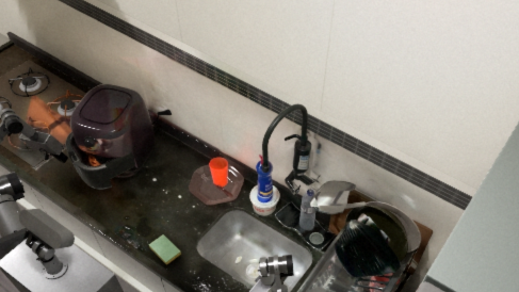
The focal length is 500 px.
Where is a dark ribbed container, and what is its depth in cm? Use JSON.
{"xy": [352, 248], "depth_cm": 161.8}
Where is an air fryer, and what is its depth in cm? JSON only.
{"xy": [122, 123], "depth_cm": 195.5}
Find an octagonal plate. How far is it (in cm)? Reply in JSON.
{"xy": [206, 194], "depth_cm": 211.0}
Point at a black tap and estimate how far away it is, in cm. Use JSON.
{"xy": [304, 163], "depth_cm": 176.7}
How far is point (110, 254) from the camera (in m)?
2.171
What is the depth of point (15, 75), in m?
2.487
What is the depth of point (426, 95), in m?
1.351
